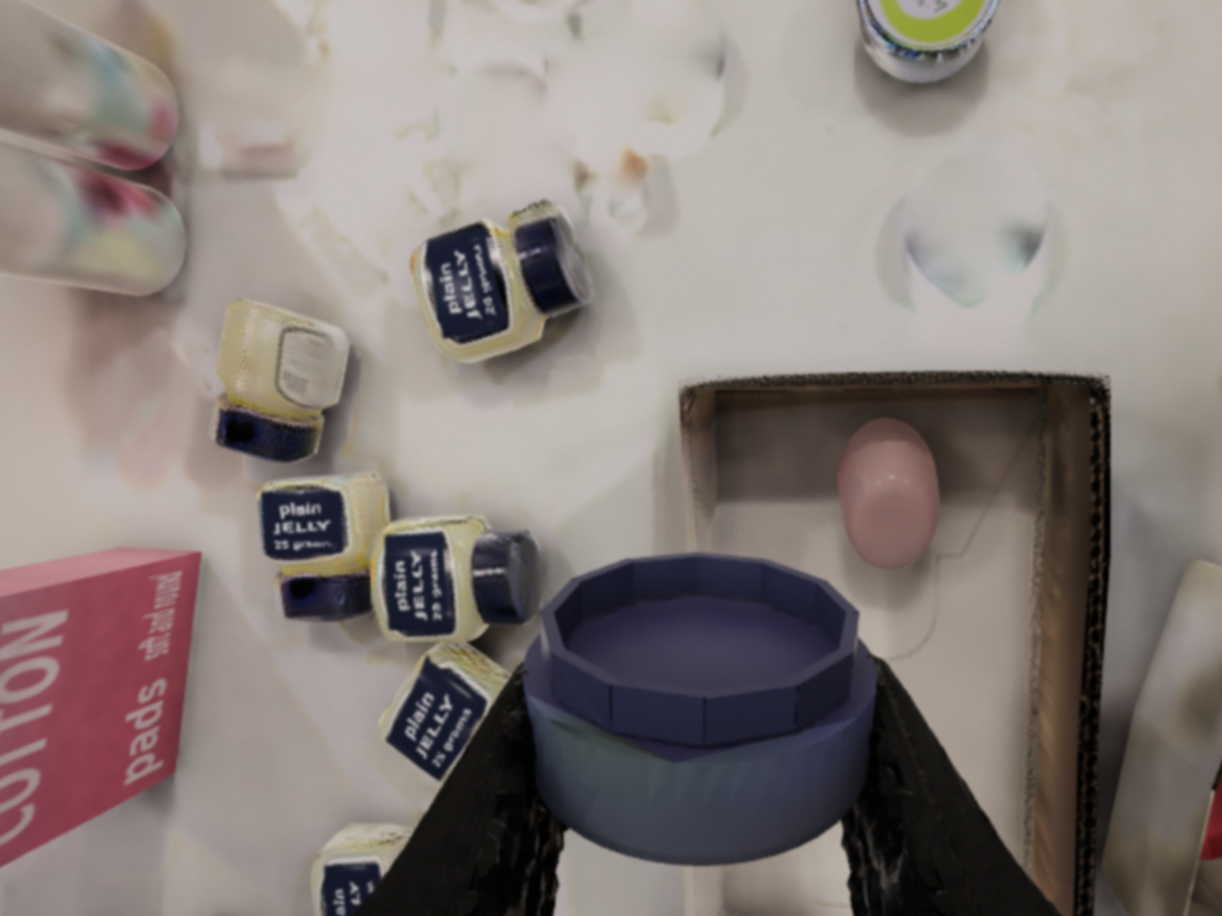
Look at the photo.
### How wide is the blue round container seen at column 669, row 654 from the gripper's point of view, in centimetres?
Around 3.4 cm, I'd say.

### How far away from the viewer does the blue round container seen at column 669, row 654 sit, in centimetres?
Close to 9.8 cm.

